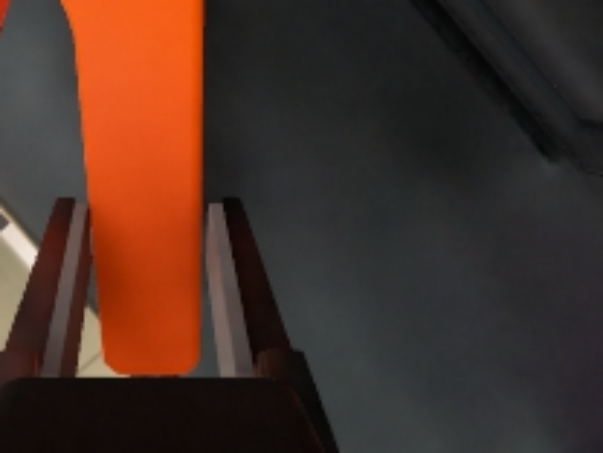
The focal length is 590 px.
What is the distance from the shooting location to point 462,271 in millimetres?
232

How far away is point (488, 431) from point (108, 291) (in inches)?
6.51

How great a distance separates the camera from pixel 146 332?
0.453 feet

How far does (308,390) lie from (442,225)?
14.5cm

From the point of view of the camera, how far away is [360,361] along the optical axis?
0.23 meters

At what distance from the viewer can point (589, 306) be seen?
247mm

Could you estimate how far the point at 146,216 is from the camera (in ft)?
0.43

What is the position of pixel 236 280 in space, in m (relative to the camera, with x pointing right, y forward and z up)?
(-0.013, 0.116, -0.010)

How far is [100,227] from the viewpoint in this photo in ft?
0.42

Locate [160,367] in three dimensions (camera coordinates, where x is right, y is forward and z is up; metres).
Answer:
(-0.034, 0.141, -0.032)

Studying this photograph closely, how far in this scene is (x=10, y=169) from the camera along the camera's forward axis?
0.18m

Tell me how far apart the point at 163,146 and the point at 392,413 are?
149mm

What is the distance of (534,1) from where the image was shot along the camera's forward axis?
16.7cm

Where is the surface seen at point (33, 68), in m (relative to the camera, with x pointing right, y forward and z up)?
(-0.089, 0.177, 0.052)

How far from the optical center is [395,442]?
0.24 metres
